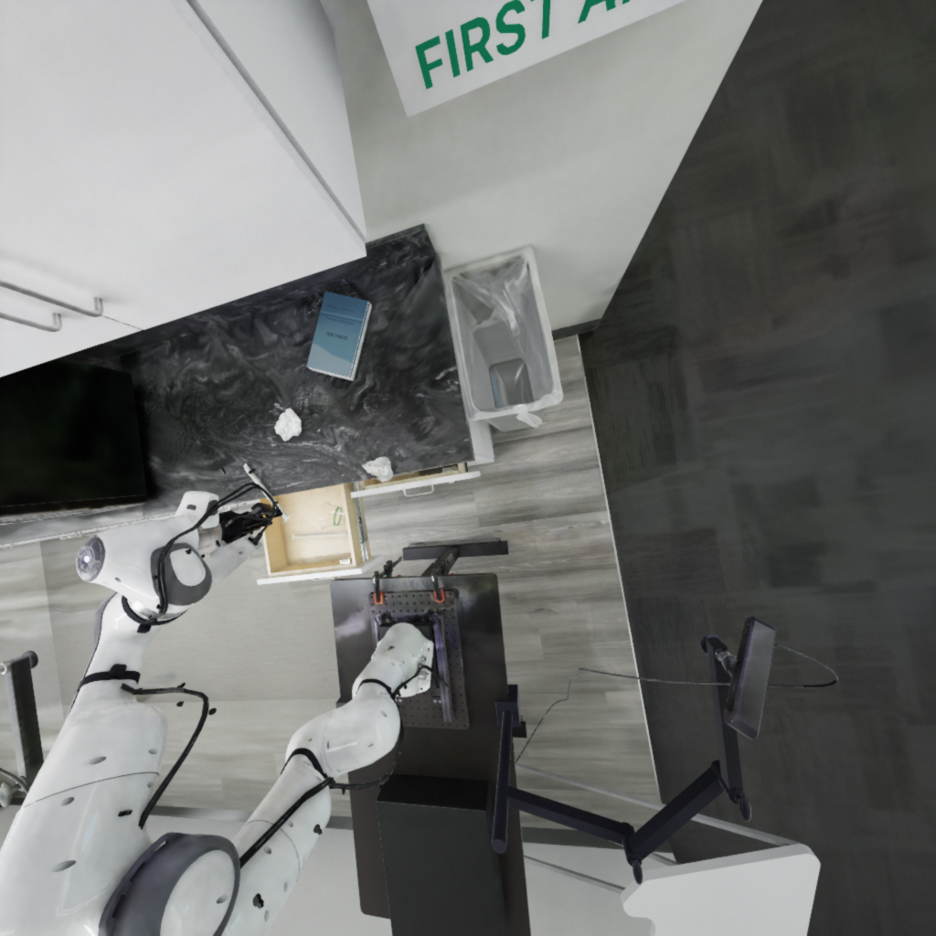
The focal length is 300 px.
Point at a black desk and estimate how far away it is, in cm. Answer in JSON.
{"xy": [462, 762], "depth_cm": 99.9}
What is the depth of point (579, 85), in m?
0.542
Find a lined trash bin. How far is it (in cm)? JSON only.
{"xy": [499, 323], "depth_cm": 126.7}
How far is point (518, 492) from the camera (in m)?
1.687
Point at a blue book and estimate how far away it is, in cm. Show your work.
Pixel: (325, 350)
Edges: (328, 371), (347, 296)
Size in pixels = sqrt((347 - 328)^2 + (371 - 296)^2) = 77 px
Physical size: about 23.0 cm
Depth = focal length * physical size / size in pixels = 300 * 23.0 / 77 = 89.6 cm
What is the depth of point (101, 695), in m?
0.440
